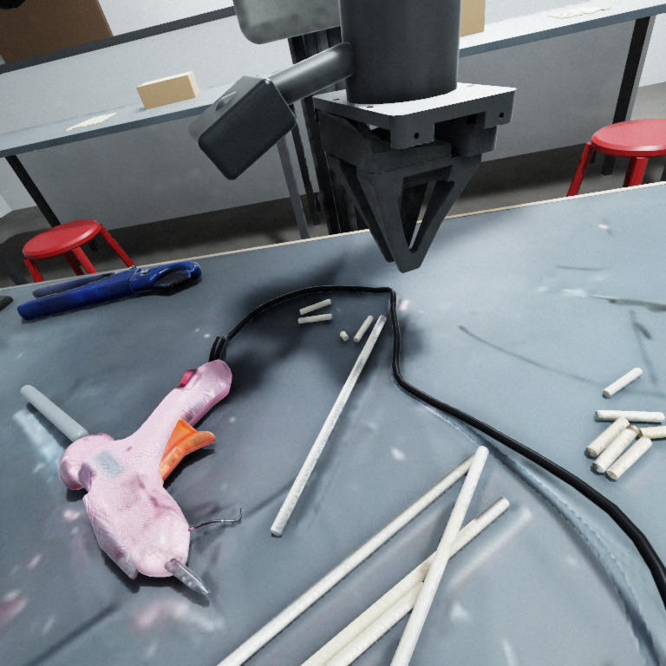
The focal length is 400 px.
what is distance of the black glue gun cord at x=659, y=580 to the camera The camera is 140 mm from the black glue gun cord at x=659, y=580.
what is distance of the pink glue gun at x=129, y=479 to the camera The camera is 211 mm from the pink glue gun at x=129, y=479.
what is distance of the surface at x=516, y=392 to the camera The camera is 239 mm from the surface at x=516, y=392.
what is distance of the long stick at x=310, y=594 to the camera The camera is 172 mm from the long stick at x=310, y=594.
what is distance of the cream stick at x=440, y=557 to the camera The camera is 169 mm from the cream stick at x=440, y=557.
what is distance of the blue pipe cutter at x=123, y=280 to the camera The camera is 414 mm from the blue pipe cutter at x=123, y=280.
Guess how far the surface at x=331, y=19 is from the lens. It's about 462 mm away.
